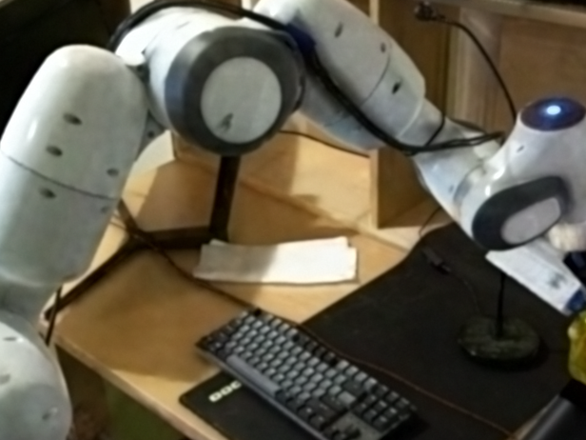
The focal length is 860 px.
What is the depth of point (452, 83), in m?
1.66
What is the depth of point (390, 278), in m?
1.53
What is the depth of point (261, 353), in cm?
131.6
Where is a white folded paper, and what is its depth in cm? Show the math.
Position in the image: (321, 252)
Opposite edges: (199, 262), (355, 259)
Size in pixels = sqrt((355 - 199)^2 + (262 - 259)^2) = 156 px
Physical size: about 29.1 cm
Distance from the camera = focal length * physical size / size in pixels = 860 * 29.1 / 156 = 160.4 cm
